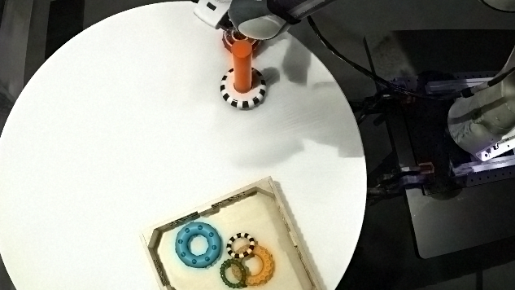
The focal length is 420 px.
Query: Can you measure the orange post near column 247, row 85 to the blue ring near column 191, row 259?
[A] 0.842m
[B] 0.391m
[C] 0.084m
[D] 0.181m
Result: [B] 0.391m
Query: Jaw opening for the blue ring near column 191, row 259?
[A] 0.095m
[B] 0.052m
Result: [A] 0.095m
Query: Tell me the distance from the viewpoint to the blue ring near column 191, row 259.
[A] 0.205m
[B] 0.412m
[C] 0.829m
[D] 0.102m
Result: [C] 0.829m
